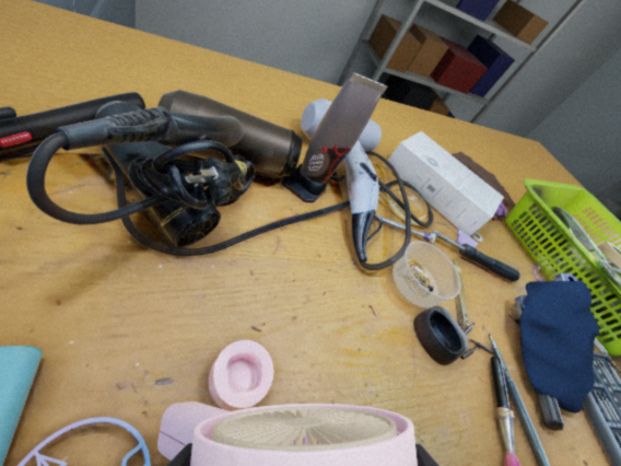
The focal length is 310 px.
Relative to the end effector, the black coiled cord at (220,188) falls on the left.
Getting the fingertips onto the brown-grey hair dryer at (180,118) requires moving 8.6 cm left, 12.2 cm up and 12.6 cm forward.
In the tool frame, the up-or-down offset from the tool line to the white cardboard box at (479,200) is 2.4 cm up.
The gap from the gripper tips to the pink round fan stand at (239,381) is around 13.7 cm.
The fingertips would draw even with the white cardboard box at (479,200) after a forward move of 34.9 cm.
In the eye-in-hand camera, the up/down gap between the gripper's aim and the black coiled cord at (220,188) is 7.3 cm up.
The left-right offset of the white cardboard box at (479,200) with respect to the end effector is 23.9 cm right.
Moving straight along its axis, the tool tip reaches the level of the black coiled cord at (220,188) after 13.1 cm.
